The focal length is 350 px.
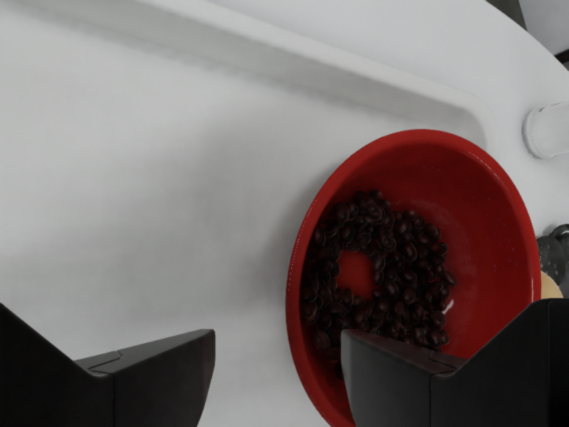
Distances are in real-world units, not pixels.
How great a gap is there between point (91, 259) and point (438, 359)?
163 mm

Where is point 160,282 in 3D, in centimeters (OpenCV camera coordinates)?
(-6.4, 3.6, 18.1)

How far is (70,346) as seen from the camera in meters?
0.165

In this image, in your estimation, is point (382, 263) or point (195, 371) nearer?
point (195, 371)

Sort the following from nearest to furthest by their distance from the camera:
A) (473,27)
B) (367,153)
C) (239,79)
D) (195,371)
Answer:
(195,371) < (367,153) < (239,79) < (473,27)

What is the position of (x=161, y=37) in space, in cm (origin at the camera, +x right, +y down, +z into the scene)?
(-6.2, -8.9, 17.6)

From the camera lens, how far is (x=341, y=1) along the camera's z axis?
0.234 metres

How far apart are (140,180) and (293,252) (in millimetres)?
90

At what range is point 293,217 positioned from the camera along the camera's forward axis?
21.0 centimetres

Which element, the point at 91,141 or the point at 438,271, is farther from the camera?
the point at 438,271

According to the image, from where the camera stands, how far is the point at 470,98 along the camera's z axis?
9.10 inches

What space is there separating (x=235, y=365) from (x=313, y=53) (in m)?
0.176

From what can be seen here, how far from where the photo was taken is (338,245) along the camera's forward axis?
0.210 m

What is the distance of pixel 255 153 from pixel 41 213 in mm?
110

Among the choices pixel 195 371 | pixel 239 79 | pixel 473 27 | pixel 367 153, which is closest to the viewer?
pixel 195 371

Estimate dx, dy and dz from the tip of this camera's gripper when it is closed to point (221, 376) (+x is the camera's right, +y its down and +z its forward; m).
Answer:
(-0.032, 0.050, 0.090)

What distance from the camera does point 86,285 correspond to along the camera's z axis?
0.169 m

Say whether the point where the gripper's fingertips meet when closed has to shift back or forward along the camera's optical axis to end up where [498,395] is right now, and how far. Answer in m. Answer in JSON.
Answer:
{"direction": "back", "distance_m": 0.063}

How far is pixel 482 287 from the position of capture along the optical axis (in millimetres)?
226

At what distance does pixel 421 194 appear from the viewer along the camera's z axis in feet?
0.736

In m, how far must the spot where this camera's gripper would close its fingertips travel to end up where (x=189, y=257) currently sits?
0.100

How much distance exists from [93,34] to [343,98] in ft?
0.461

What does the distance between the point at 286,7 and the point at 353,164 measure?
0.415ft

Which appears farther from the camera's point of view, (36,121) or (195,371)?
(36,121)

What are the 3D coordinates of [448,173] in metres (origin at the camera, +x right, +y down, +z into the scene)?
(0.097, -0.023, 0.206)

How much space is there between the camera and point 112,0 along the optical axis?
15.8 cm

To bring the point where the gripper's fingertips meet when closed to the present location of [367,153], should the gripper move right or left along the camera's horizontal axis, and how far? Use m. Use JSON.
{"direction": "right", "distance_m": 0.040}
